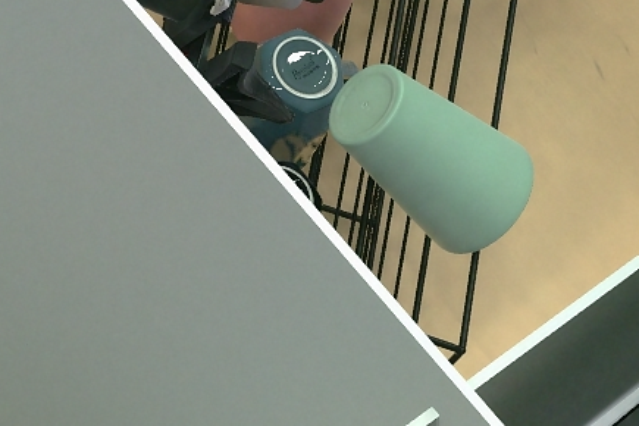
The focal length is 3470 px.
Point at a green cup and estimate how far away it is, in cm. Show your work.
Position in the image: (441, 193)
Edges: (357, 72), (511, 226)
Apparent span = sqrt((511 - 357)**2 + (226 - 72)**2) = 218 px
Actual span ~ 14.7 cm
Depth = focal length * actual span / apparent span = 3470 * 14.7 / 218 = 234.0 cm
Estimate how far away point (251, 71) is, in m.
2.129
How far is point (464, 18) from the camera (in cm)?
253.3
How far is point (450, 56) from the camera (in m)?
2.689
